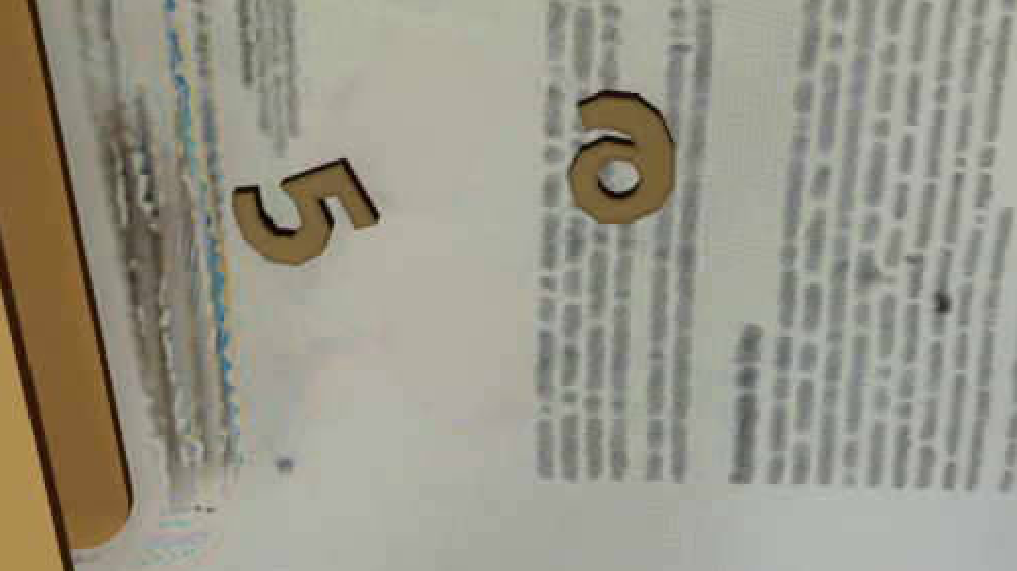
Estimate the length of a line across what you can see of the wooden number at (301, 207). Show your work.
Physical span ≈ 1.0 cm
Edges: (286, 177), (323, 249)
Apparent span = √((323 - 286)² + (249 - 177)²) = 81 px
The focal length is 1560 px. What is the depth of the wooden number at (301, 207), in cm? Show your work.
Distance = focal length × physical span / apparent span = 1560 × 1.0 / 81 = 19.3 cm
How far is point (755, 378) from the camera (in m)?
0.205
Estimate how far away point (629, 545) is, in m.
0.214
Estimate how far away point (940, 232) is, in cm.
19.9
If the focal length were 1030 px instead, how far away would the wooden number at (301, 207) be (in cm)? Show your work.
Distance = focal length × physical span / apparent span = 1030 × 1.0 / 81 = 12.7 cm
